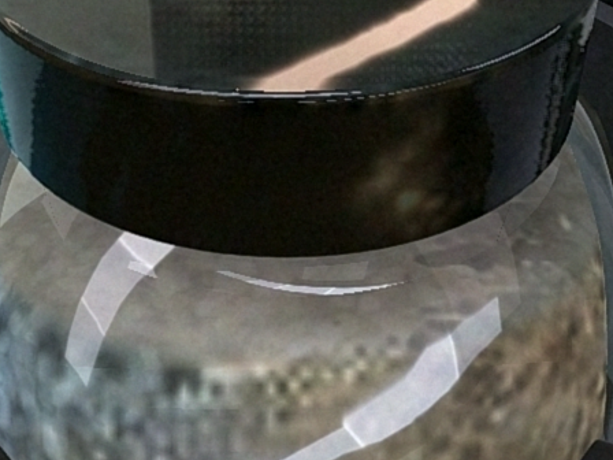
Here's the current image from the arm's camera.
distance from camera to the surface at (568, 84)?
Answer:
9.8 centimetres
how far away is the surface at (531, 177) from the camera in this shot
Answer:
10.0 centimetres
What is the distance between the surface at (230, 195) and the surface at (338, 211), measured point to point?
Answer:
1.0 centimetres
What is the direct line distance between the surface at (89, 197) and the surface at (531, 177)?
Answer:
4.3 centimetres
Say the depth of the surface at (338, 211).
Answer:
8.9 centimetres
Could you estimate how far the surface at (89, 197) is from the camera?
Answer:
9.4 centimetres
